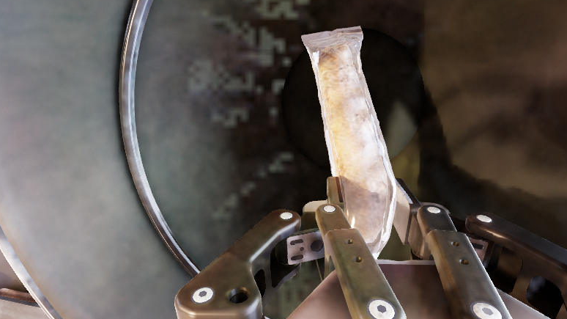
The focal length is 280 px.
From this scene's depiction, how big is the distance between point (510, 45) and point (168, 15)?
198 millimetres

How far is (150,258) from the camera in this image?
152 mm

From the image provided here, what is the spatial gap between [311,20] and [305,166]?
153mm

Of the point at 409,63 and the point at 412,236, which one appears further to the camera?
the point at 409,63

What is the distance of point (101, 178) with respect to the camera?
0.455 ft

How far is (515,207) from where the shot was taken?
0.169m

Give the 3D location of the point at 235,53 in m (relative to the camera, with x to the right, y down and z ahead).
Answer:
(-0.034, -0.076, 0.216)

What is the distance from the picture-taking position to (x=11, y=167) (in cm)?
10.7

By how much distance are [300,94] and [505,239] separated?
267 millimetres

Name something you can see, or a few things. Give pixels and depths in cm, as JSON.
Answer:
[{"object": "packaged snack stick", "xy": [371, 210], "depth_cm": 14.6}]

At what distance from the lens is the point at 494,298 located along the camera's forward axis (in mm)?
67

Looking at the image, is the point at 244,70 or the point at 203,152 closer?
the point at 203,152

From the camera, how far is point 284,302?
184 mm

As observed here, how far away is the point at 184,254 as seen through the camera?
0.161m

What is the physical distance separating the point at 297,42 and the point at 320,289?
25.9 cm

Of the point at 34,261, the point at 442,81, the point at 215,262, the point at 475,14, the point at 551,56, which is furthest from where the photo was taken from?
the point at 442,81

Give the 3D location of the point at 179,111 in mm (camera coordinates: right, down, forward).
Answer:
(-63, -29, 182)

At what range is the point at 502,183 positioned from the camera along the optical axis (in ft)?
0.606
